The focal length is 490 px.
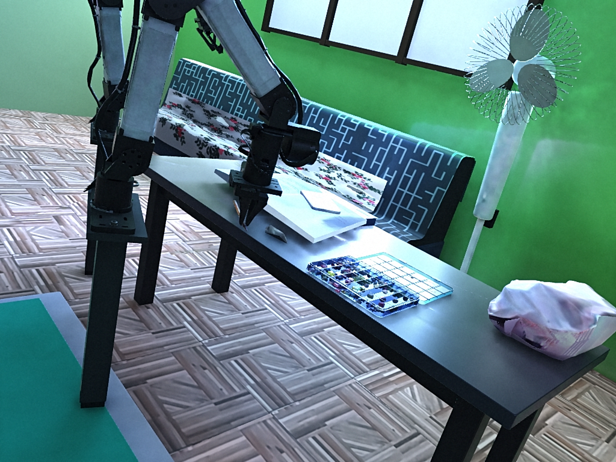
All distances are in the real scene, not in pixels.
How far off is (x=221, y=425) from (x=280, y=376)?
0.25 metres

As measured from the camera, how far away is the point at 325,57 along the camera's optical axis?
267.7 centimetres

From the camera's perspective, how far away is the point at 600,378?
1759 mm

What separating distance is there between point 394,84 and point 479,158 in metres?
0.58

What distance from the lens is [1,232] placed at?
5.461 ft

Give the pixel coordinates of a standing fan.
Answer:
[535,84]

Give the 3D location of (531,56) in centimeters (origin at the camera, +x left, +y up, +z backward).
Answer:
(-76.3, 59.4, -167.5)

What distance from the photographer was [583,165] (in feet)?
5.88

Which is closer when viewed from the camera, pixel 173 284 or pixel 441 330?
pixel 441 330

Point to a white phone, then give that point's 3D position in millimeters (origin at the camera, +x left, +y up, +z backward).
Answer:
(315, 199), at (-18, 78, -1205)

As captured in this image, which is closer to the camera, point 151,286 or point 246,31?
point 246,31

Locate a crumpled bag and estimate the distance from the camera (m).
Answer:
(555, 324), 0.786 m

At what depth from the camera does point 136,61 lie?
2.599 ft

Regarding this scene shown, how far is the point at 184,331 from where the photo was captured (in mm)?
1395

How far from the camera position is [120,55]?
1.33m

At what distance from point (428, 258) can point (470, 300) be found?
0.636ft

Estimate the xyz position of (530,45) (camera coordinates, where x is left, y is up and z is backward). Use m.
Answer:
(-0.758, 0.631, -1.671)

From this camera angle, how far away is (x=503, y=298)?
33.89 inches

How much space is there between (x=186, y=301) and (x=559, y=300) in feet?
3.58

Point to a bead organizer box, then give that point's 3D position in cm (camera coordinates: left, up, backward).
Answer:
(363, 273), at (-10.5, -8.0, -92.5)
